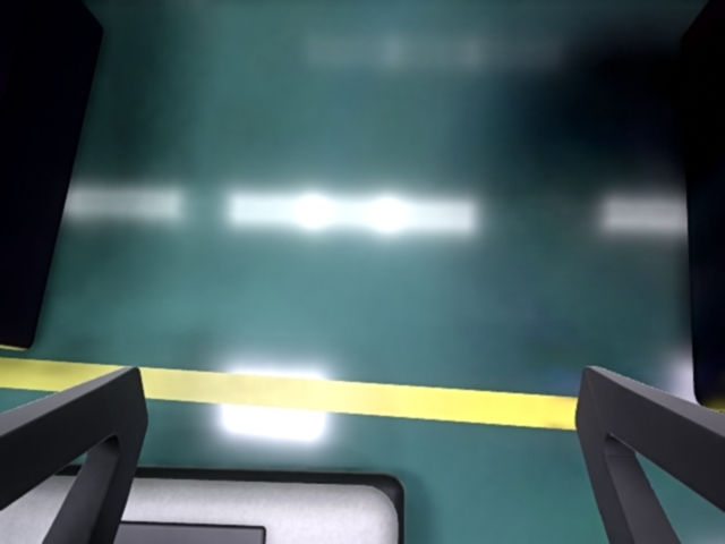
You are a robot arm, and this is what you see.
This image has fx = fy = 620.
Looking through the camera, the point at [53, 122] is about 35.6 inches away.
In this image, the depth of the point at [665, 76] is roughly 36.5 inches.
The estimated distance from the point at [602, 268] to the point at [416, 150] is 12.6 inches.
